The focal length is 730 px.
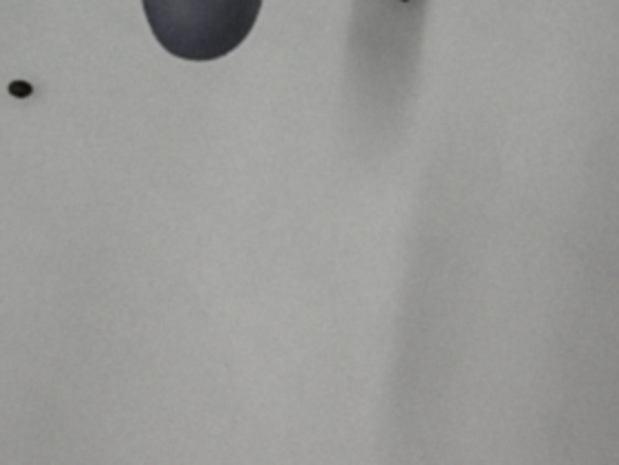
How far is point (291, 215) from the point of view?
31.8cm

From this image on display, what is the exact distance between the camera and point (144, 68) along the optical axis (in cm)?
33.7

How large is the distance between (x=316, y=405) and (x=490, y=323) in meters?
0.08

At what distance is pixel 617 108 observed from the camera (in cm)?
31.1

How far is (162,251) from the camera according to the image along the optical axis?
12.67 inches

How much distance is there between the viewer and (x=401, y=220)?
0.31m

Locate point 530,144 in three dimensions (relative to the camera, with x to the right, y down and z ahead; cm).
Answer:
(9.7, -3.9, 31.3)

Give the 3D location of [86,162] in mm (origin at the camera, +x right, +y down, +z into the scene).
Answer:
(-97, -31, 332)

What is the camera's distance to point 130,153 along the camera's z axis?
331 millimetres

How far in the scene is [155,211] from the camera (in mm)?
325

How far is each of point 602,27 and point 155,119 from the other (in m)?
0.20

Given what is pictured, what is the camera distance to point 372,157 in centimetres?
31.9

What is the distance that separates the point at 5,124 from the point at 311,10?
145mm

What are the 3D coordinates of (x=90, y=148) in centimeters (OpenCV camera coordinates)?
(-9.5, -3.7, 33.3)

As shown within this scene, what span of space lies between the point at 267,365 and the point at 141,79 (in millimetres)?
139

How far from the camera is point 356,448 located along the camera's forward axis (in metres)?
0.30
